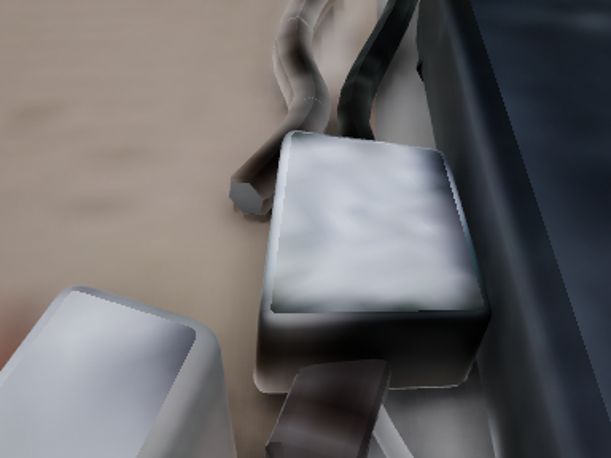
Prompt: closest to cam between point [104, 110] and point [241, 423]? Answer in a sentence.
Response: Point [241, 423] is closer to the camera.

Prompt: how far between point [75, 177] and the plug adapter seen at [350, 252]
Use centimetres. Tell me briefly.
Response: About 8.7 cm apart.

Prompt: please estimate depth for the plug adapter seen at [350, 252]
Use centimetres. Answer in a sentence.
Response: That's 13.2 cm.

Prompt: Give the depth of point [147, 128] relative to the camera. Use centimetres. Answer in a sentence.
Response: I'd estimate 20.2 cm.

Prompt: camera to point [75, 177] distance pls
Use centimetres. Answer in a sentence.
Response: The camera is 18.6 cm from point [75, 177].

